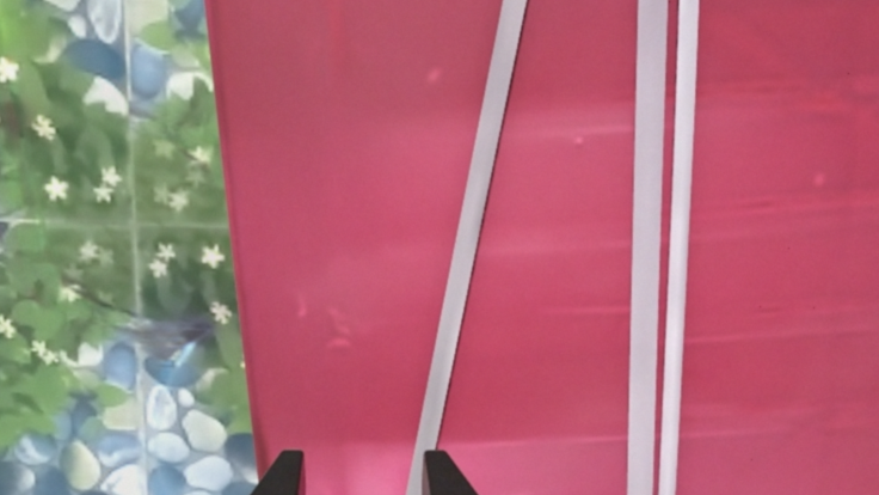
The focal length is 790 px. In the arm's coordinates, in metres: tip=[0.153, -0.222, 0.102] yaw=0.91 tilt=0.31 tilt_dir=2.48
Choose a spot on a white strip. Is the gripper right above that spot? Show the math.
White strip: pixel (495, 95)
Where the gripper would land: (361, 290)
Gap right in the image ~ 0.046 m
Gap up in the image ~ 0.071 m
Image right, in the arm's axes = (cos(yaw), sin(yaw)) = (cos(0.91), sin(0.91)) = (0.614, 0.790)
Image up, in the arm's axes = (-sin(yaw), cos(yaw)) = (-0.790, 0.614)
Move = gap right * image right + gap up * image up = 0.046 * (0.614, 0.790) + 0.071 * (-0.790, 0.614) = (-0.028, 0.080) m
New position = tip + move = (0.153, -0.222) + (-0.028, 0.080) = (0.125, -0.142) m
Length of the move = sqrt((-0.028)**2 + 0.080**2) = 0.085 m
Lined up (within 0.02 m)? 0.085 >= 0.02, so no
